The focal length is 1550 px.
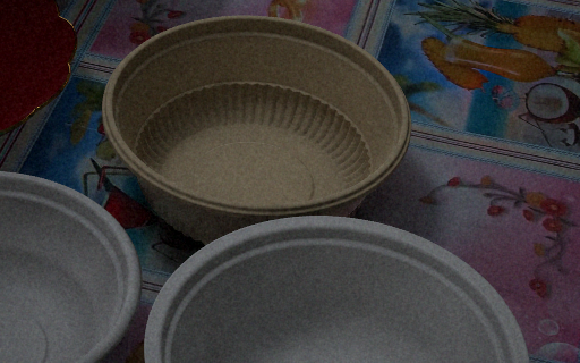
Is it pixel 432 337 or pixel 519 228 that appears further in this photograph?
pixel 519 228

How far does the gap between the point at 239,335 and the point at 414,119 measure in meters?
0.19

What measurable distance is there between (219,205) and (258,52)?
0.442 ft

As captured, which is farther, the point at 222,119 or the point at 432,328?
the point at 222,119

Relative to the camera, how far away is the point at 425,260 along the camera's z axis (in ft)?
2.17

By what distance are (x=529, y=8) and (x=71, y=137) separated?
11.24 inches

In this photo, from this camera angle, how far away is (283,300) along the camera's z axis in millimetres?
676

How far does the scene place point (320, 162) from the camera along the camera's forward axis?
2.555 ft

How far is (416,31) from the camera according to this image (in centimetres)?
87.0

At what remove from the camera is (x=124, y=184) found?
0.76m

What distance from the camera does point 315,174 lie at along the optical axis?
772 millimetres

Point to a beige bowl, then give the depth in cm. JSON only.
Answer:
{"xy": [298, 123], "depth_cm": 79.6}

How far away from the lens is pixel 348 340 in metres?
0.68

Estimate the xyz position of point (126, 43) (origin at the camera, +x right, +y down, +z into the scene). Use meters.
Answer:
(-0.089, -0.075, 0.842)

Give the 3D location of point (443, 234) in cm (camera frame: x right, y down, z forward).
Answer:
(7.4, 2.5, 74.8)

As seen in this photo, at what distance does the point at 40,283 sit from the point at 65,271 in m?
0.01

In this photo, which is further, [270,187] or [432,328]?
[270,187]

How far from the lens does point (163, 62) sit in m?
0.77
